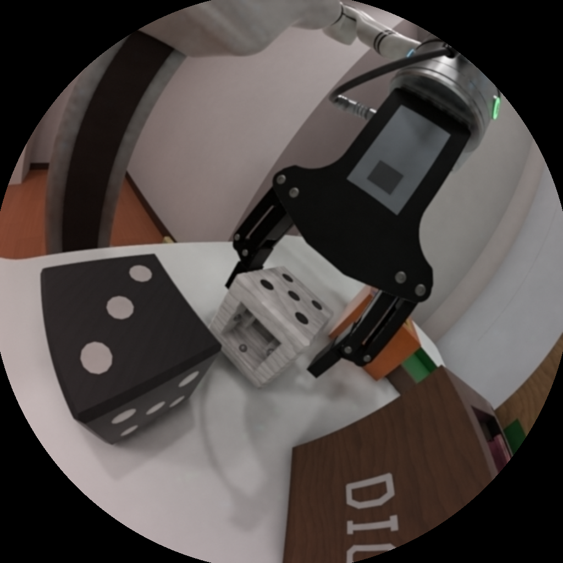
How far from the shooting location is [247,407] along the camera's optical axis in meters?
0.090

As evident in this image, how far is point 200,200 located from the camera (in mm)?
1156

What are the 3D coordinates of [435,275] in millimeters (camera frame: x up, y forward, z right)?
(22, 598, 582)

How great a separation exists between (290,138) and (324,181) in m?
1.004

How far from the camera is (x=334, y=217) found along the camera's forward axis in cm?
8.0

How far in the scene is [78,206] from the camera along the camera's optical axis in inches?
8.32

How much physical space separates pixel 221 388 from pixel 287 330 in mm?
49

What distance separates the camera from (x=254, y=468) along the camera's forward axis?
63 mm

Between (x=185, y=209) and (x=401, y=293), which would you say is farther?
(x=185, y=209)

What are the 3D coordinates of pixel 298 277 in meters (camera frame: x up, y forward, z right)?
(0.006, 0.271, 0.024)

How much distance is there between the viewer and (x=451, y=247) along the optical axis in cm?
55.1

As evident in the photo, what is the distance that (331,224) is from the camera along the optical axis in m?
0.081

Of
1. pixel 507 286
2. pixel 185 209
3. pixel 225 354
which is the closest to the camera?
pixel 225 354

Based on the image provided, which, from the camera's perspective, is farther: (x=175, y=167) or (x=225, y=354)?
(x=175, y=167)

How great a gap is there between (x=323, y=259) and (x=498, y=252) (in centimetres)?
73.4

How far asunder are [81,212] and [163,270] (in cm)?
39.0

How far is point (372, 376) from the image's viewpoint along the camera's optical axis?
174mm
